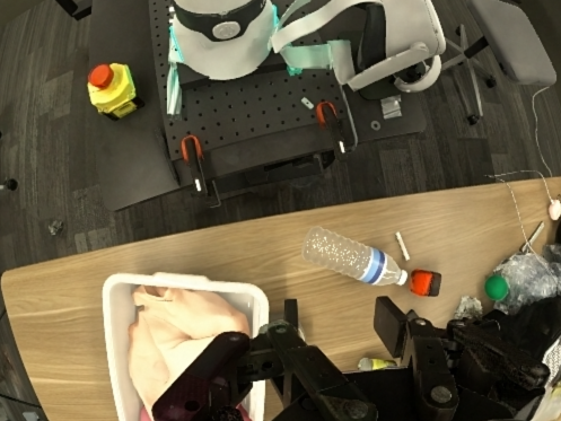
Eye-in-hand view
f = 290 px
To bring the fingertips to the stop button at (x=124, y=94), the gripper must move 28 cm to the left, 23 cm up and 24 cm forward.
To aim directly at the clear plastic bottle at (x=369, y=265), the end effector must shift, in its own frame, down.
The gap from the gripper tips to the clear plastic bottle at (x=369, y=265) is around 31 cm.
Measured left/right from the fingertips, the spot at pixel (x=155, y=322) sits 25 cm to the left.
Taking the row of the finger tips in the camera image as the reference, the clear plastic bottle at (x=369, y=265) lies above it.
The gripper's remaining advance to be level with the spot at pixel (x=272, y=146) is 31 cm.
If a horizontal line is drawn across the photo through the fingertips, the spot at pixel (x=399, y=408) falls below it.
